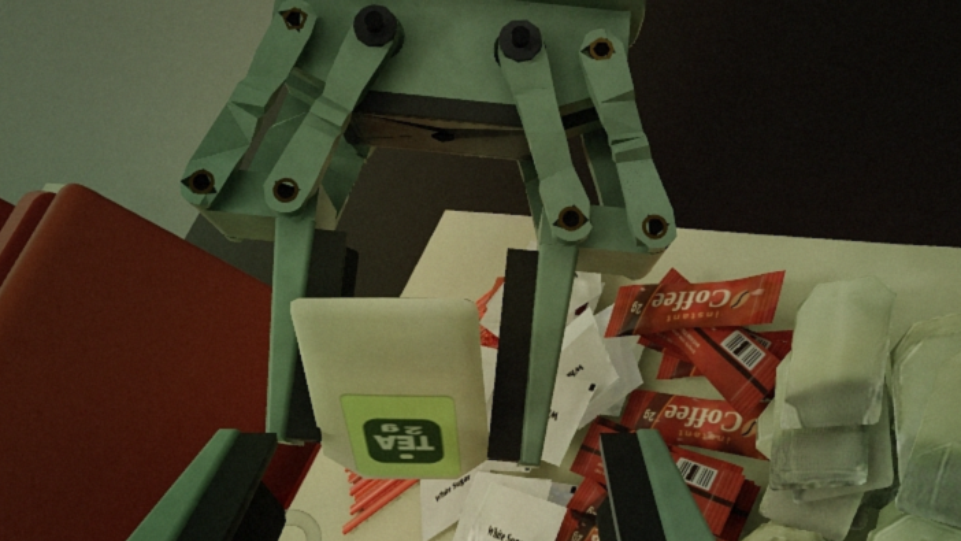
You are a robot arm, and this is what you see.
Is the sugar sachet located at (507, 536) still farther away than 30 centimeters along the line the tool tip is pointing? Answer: no
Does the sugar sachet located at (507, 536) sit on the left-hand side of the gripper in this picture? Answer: no
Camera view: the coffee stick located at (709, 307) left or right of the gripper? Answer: Right, I think.
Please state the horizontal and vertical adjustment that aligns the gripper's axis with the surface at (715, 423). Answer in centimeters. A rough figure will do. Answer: To center the surface at (715, 423) on the tool axis, the gripper moves 11 centimeters to the right and 9 centimeters down.
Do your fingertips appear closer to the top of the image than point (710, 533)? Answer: Yes.
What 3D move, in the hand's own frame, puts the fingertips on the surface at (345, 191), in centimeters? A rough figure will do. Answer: The fingertips will meet the surface at (345, 191) after a gripper-frame move of 3 centimeters to the left, 4 centimeters up and 7 centimeters forward.
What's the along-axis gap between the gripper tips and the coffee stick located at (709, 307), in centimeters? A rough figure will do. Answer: Roughly 20 centimeters ahead of the tips.
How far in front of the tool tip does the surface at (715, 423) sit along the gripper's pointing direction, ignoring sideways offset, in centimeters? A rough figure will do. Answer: Estimated 19 centimeters.
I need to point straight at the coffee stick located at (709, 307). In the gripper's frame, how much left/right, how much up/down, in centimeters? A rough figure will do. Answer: Move the gripper 10 centimeters to the right and 4 centimeters down.
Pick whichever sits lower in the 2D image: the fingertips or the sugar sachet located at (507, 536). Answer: In the 2D image, the sugar sachet located at (507, 536) appears lower than the fingertips.
